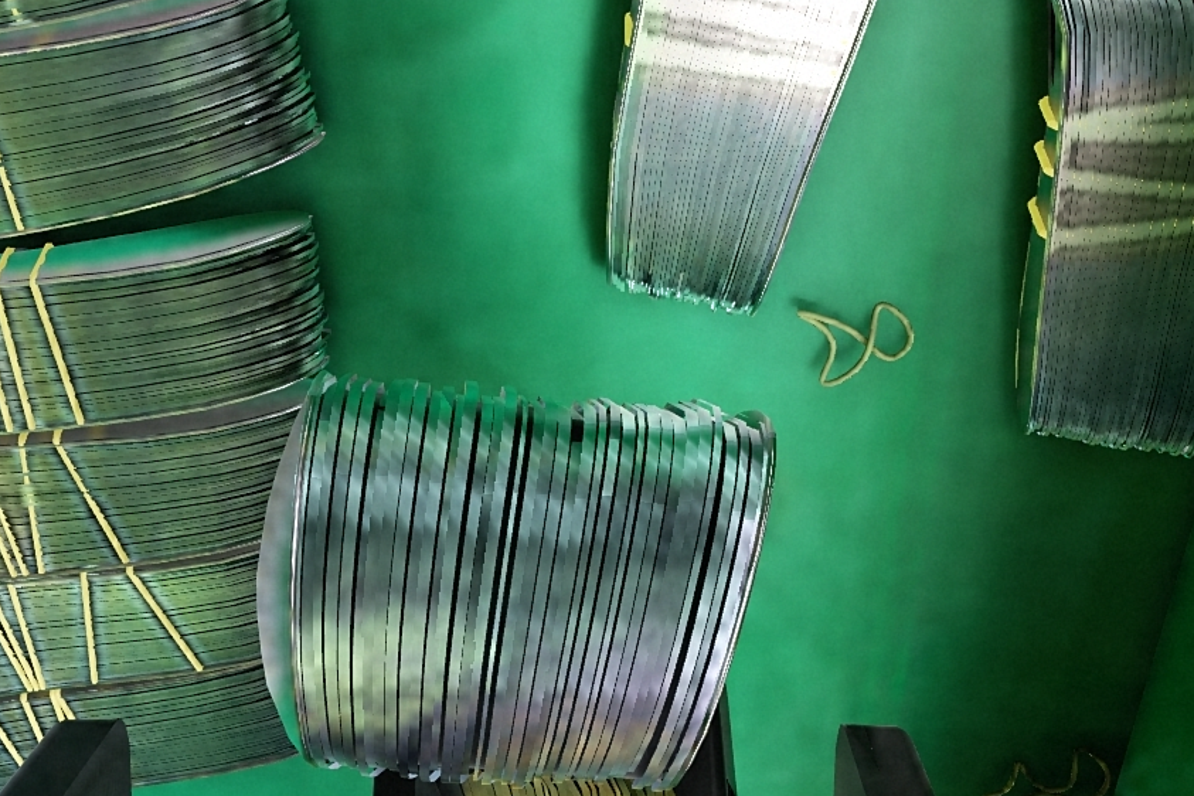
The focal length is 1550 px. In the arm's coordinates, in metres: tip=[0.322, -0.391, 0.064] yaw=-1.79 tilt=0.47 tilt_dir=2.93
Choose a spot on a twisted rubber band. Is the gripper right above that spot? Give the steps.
Twisted rubber band: at (809, 317)
Where the gripper would land: (500, 620)
Offset right in the image: about 0.054 m
Offset up in the image: about -0.063 m (measured parallel to the ground, though from here the point appears above the landing spot)
Image right, in the arm's axes = (cos(yaw), sin(yaw)) = (cos(-1.79), sin(-1.79)) = (-0.217, -0.976)
Image up, in the arm's axes = (-sin(yaw), cos(yaw)) = (0.976, -0.217)
Move = offset right * image right + offset up * image up = 0.054 * (-0.217, -0.976) + (-0.063) * (0.976, -0.217) = (-0.073, -0.039) m
Goal = tip + move = (0.322, -0.391) + (-0.073, -0.039) = (0.249, -0.430) m
Distance to move = sqrt((-0.073)^2 + (-0.039)^2) = 0.083 m
Lined up (within 0.02 m)? 0.083 >= 0.02, so no
